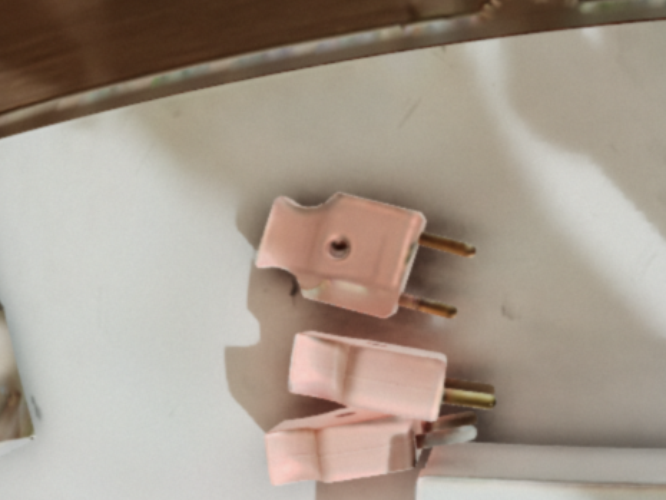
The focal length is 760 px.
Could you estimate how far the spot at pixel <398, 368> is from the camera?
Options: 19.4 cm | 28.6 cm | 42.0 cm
19.4 cm
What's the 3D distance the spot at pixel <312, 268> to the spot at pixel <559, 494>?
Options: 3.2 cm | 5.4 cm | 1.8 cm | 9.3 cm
9.3 cm
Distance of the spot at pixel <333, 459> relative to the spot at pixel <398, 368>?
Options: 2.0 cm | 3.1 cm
3.1 cm
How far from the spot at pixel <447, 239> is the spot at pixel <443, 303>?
1.8 cm.
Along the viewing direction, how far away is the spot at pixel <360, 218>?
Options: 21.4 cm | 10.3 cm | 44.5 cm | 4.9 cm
21.4 cm
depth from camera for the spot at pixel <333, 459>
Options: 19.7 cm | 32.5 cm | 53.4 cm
19.7 cm
